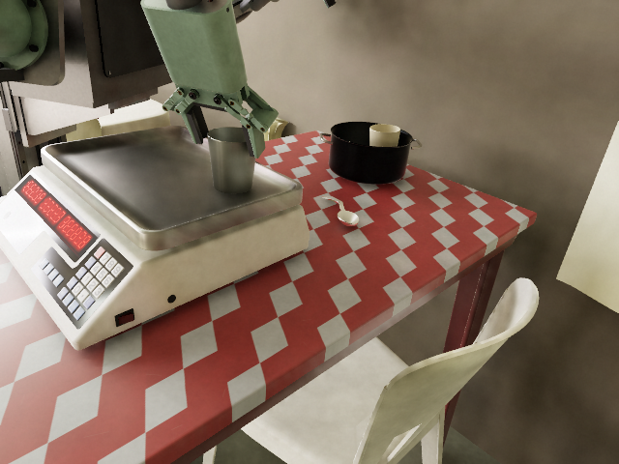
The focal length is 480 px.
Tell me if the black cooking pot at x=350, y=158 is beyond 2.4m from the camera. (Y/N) N
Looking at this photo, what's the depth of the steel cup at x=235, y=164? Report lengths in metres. From where the picture was taken, the steel cup at x=235, y=164 is about 0.623m away.
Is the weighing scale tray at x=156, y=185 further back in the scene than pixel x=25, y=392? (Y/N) Y
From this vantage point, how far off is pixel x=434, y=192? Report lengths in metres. Looking through the camera, pixel x=434, y=192 is about 0.976m away.
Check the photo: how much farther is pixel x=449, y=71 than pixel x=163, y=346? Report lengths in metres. The extra depth of pixel x=449, y=71 over pixel x=163, y=346 is 0.541m.
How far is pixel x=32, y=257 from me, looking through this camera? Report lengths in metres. In this image, the depth of pixel x=32, y=257 is roughly 0.599m.
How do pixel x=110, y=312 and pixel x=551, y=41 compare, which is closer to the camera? For pixel x=110, y=312 versus pixel x=551, y=41, closer to the camera is pixel x=110, y=312.
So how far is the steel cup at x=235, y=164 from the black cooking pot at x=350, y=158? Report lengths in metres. The 3D distance between the steel cup at x=235, y=164 and the black cooking pot at x=350, y=158 comes to 0.391m.
